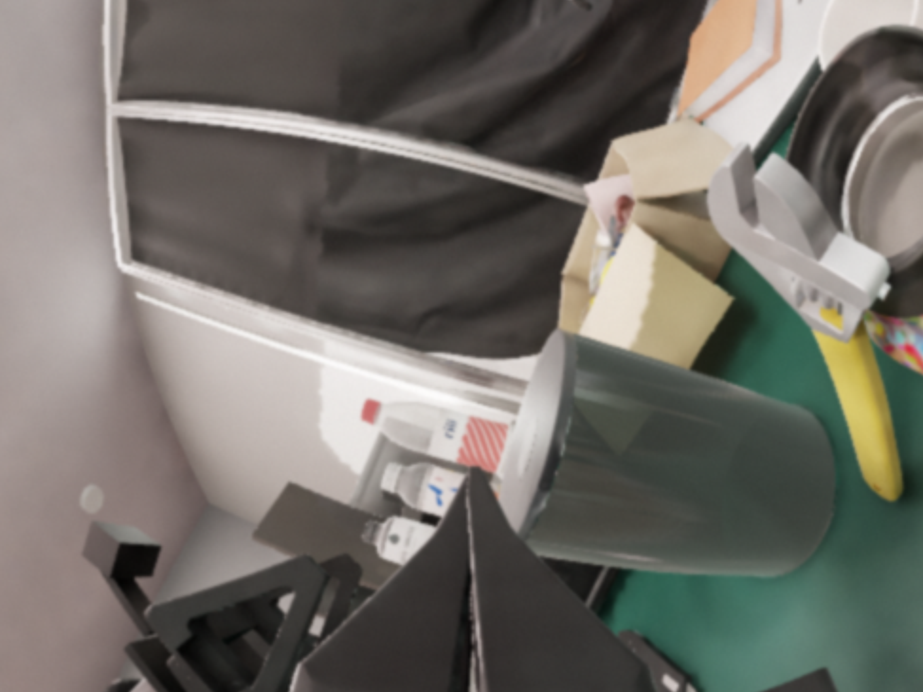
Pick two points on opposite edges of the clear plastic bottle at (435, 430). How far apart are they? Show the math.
Real size ≈ 6.0 cm
Edge pixels: (429, 455), (441, 407)
Size in the image = √((441 − 429)² + (455 − 407)²) = 49 px
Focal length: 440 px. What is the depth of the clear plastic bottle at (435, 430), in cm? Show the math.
Distance from the camera = focal length × real size ÷ size in the image = 440 × 6.0 ÷ 49 = 53.9 cm
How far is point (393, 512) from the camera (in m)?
0.880
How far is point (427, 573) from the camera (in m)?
0.064
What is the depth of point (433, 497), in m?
0.530
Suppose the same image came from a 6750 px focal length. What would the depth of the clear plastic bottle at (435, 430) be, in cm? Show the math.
Distance from the camera = focal length × real size ÷ size in the image = 6750 × 6.0 ÷ 49 = 826.5 cm
